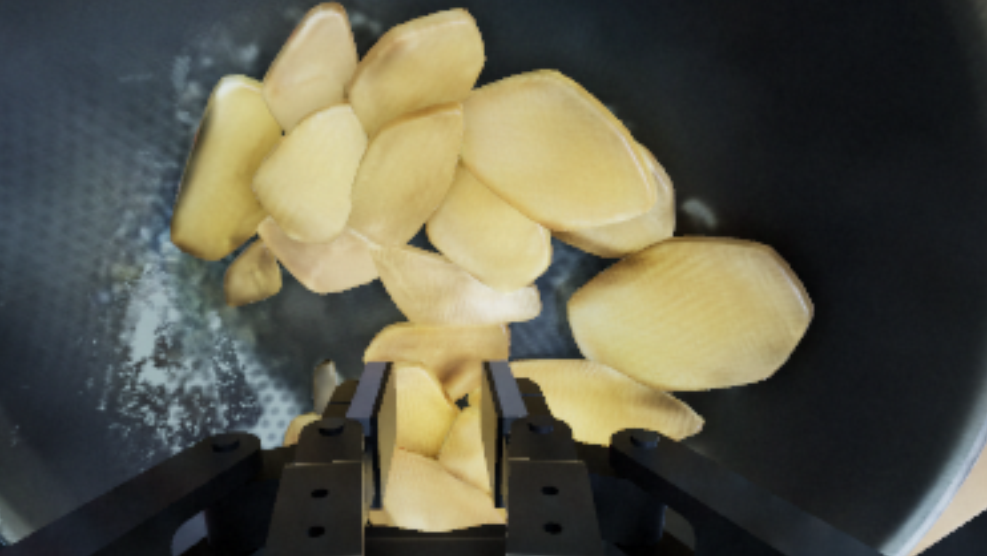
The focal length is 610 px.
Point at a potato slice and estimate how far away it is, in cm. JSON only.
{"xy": [312, 166], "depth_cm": 20.3}
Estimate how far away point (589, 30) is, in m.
0.17
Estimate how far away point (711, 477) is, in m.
0.10
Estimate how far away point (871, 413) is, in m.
0.18
